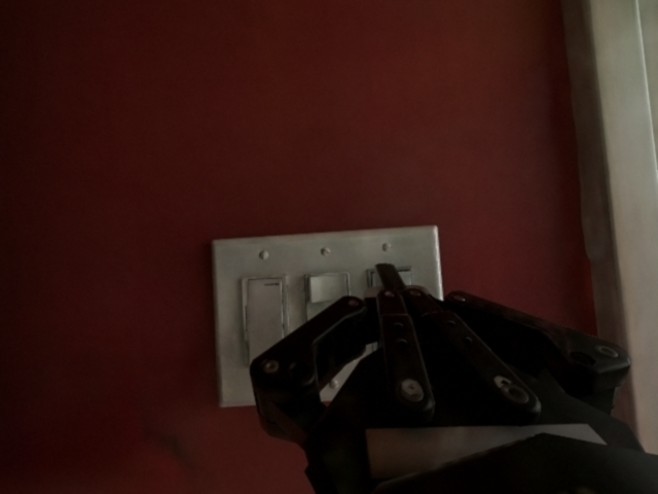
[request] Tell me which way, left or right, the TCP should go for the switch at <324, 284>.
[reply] Left.
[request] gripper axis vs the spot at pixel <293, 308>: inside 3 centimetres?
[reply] No.
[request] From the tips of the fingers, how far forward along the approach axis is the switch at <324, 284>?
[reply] 13 millimetres.
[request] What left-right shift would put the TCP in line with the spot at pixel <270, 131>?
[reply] Left by 81 millimetres.
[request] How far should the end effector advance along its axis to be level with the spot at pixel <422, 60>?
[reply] 88 millimetres.
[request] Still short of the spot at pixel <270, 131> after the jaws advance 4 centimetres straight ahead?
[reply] Yes.
